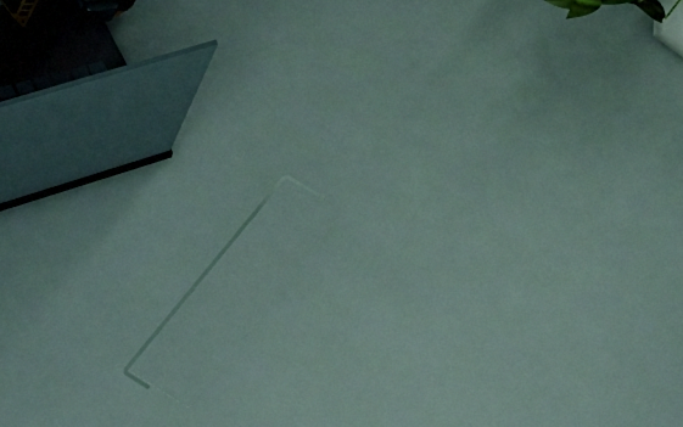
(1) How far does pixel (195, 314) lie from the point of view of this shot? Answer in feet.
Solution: That's 6.0 ft.
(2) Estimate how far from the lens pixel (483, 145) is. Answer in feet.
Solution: Looks like 6.6 ft.
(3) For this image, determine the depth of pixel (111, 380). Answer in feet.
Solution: Looks like 5.8 ft.
